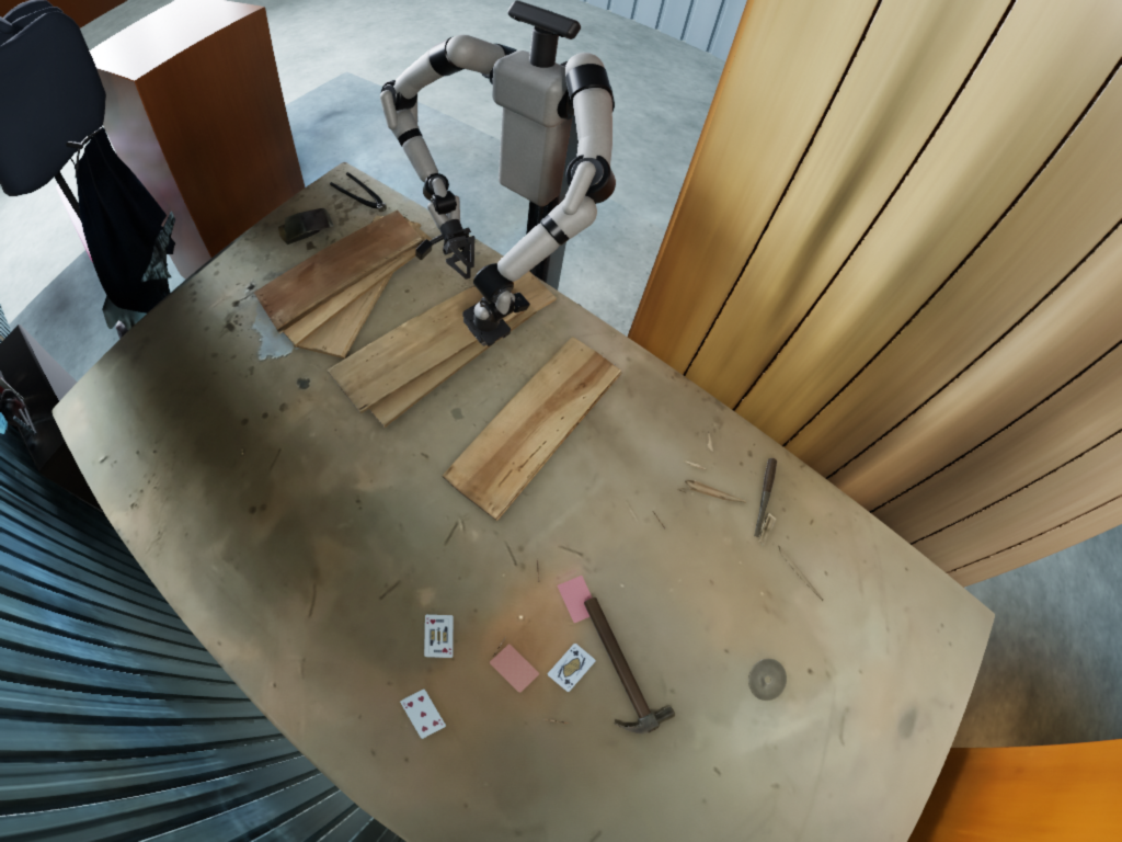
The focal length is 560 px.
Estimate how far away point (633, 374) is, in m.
1.383
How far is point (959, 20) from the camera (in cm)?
46.5
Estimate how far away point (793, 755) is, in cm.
100.4
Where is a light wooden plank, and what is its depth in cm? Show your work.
Location: (526, 437)
Edges: (507, 403), (558, 447)
Apparent size = sqrt((558 - 507)**2 + (447 - 403)**2) = 67 px
True size ~ 15.7 cm
Depth = focal length * true size / apparent size = 560 * 15.7 / 67 = 131.2 cm
